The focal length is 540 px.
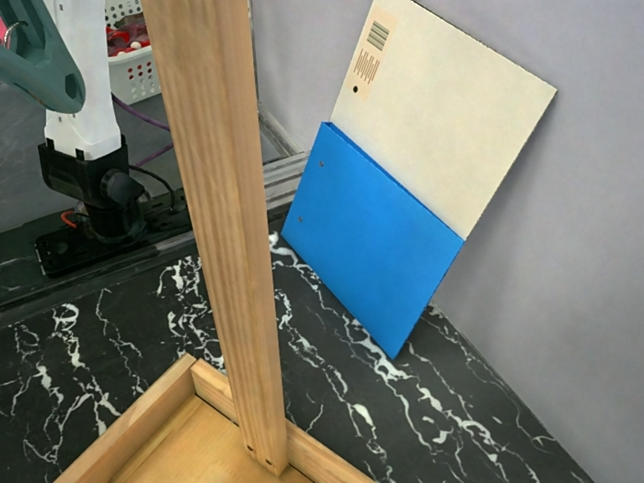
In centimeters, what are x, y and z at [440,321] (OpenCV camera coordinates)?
(13.7, 9.2, 61.8)

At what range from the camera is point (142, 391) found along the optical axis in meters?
0.546

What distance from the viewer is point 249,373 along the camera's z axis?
369mm

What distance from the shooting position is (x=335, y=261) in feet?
2.056

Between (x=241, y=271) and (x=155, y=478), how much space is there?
0.982ft

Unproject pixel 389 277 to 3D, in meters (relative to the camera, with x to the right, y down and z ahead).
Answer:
(0.071, 0.038, 0.566)

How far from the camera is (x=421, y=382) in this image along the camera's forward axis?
0.564 metres

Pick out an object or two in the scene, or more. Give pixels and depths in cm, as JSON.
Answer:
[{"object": "blue folder", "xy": [385, 240], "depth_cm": 56.4}, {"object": "wooden rack", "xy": [191, 68], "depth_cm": 20.7}, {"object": "cream rectangular panel", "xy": [480, 103], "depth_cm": 46.4}]

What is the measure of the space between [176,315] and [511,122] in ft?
1.336

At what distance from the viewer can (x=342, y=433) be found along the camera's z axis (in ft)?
1.717

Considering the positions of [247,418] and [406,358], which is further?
[406,358]

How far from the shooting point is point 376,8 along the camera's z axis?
1.793ft

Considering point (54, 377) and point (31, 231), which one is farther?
point (31, 231)

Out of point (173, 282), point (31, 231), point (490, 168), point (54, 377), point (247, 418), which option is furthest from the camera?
point (31, 231)

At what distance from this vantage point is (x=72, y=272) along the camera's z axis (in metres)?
0.653

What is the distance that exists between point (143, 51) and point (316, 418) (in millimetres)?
625

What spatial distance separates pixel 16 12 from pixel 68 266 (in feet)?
1.757

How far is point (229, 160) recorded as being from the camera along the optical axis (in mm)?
229
